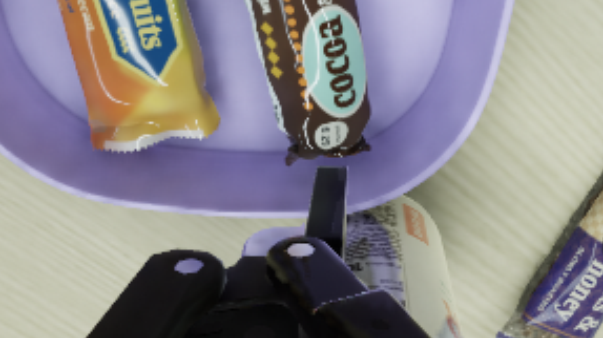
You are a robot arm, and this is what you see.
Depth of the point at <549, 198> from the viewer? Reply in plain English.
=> The image puts the point at <549, 198> at a depth of 10.8 in.
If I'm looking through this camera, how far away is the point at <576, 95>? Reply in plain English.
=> The camera depth at the point at <576, 95> is 10.1 in.
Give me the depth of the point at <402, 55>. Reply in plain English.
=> Along the camera's viewing axis, the point at <402, 55> is 9.9 in out.
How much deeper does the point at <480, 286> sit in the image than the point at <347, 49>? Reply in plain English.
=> With the point at <347, 49> set to zero depth, the point at <480, 286> sits at 2.8 in.
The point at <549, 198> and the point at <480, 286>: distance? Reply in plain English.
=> The Euclidean distance from the point at <549, 198> to the point at <480, 286> measures 1.9 in.
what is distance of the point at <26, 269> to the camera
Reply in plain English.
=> Judging by eye, the point at <26, 269> is 12.0 in from the camera.
